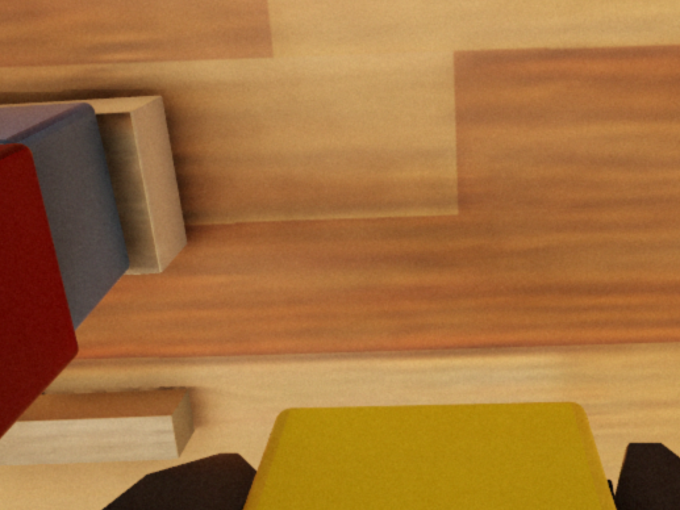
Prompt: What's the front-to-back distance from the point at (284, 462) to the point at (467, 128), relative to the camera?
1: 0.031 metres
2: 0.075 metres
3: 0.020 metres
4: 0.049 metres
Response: 2

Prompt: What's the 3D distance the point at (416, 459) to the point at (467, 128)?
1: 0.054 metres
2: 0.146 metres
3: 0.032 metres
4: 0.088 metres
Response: 4

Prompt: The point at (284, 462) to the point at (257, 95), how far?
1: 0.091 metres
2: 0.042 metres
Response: 1

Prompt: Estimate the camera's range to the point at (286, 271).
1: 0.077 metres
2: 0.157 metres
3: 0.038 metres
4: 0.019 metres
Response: 2

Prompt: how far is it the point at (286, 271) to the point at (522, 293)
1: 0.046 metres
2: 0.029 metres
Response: 1

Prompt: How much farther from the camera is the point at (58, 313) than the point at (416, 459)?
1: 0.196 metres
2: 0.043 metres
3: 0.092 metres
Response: 2

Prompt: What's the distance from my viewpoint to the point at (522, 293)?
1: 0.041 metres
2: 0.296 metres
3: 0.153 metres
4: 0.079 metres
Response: 3

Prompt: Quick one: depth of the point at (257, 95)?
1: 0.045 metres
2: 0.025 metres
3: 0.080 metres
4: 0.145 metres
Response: 4

